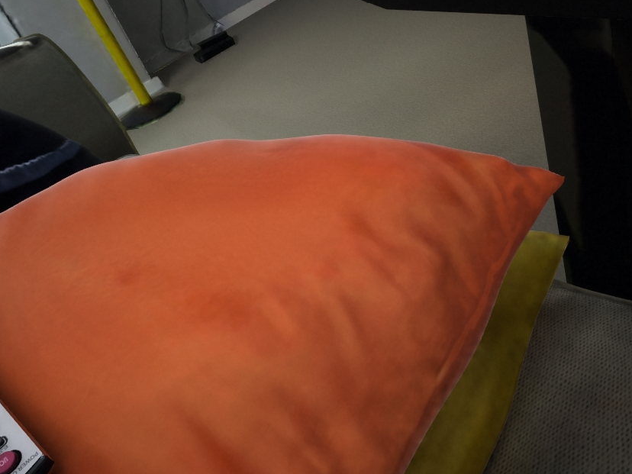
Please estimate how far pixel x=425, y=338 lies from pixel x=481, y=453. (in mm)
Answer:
133 millimeters.
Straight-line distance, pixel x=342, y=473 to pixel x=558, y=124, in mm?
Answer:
382 millimeters.
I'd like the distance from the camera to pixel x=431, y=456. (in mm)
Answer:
327 millimeters.
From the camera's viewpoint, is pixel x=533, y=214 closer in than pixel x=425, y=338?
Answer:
No.
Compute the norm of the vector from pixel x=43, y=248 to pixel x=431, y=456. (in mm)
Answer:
250 millimeters.
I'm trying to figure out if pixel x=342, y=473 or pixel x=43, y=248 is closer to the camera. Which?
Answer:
Pixel x=342, y=473.
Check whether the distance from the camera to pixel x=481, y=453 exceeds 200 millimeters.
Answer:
Yes.
